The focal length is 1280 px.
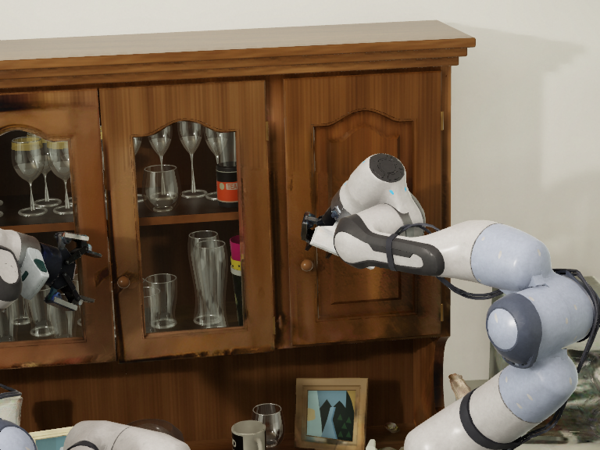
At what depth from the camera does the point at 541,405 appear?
83.65 inches

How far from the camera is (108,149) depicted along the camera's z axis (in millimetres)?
2617

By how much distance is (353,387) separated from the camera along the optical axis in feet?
9.988

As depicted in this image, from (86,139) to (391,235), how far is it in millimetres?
705

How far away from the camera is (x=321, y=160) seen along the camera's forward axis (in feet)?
8.840

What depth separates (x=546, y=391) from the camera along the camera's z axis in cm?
210.4

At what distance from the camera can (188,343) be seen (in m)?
2.746

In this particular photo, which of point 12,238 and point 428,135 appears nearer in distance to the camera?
point 12,238

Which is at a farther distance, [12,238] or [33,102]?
[33,102]

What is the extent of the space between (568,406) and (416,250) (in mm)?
796

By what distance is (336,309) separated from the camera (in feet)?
9.134

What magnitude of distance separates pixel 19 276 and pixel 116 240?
1.296 ft

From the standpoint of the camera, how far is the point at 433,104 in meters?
2.684

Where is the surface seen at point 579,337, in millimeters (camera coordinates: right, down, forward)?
(463, 186, 2129)

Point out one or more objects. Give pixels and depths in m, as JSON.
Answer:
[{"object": "glass door", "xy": [197, 187], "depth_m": 2.674}]

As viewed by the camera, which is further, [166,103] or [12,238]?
[166,103]

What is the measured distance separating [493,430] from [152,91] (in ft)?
3.182

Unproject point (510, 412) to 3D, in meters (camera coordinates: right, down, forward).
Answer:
(0.354, 0.316, 2.161)
